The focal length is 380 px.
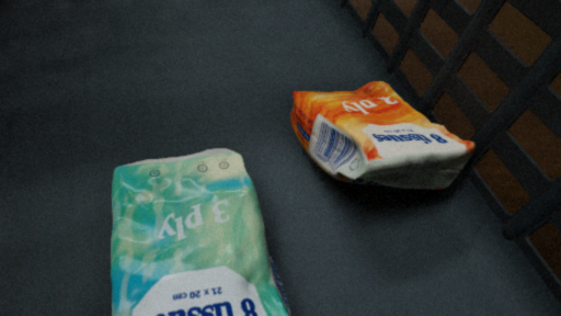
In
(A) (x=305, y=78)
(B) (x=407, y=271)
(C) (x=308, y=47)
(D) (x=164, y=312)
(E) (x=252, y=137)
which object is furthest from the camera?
(C) (x=308, y=47)

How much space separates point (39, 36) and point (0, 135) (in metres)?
0.080

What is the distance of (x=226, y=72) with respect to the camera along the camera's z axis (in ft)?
0.726

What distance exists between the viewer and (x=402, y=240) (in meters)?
0.162

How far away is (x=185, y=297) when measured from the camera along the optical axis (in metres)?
0.111

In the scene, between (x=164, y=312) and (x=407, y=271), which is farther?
(x=407, y=271)

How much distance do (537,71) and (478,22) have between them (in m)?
0.035

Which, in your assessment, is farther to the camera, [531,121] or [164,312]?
[531,121]

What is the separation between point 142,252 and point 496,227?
0.139 metres

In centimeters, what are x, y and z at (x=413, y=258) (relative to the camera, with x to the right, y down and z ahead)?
(5.6, 4.2, 15.7)

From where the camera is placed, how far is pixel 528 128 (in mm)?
267

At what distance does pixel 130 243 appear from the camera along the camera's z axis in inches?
4.76

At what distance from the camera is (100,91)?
20.0 cm

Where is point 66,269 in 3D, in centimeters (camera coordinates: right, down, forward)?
(-7.9, 4.1, 13.8)

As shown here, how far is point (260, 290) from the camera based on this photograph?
0.120 meters

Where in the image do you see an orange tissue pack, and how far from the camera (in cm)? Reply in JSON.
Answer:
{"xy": [350, 149], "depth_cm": 15.5}

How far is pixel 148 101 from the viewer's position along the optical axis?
19.9cm
